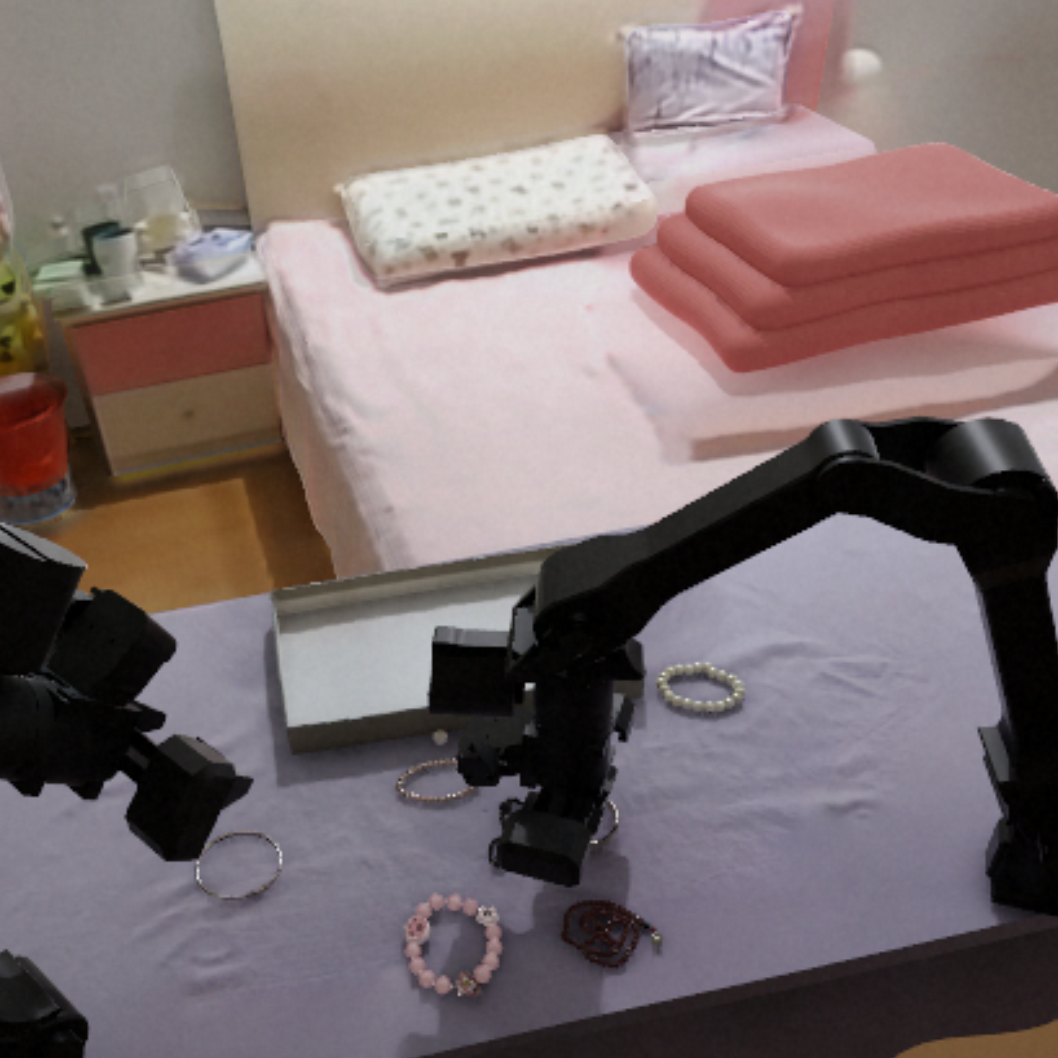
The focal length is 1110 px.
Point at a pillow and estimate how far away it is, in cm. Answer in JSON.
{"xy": [482, 231], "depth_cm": 253.4}
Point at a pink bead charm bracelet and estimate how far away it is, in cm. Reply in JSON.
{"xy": [415, 929], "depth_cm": 85.8}
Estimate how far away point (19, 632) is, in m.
0.548
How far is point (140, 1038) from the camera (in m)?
0.820
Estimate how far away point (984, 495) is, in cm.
60.7
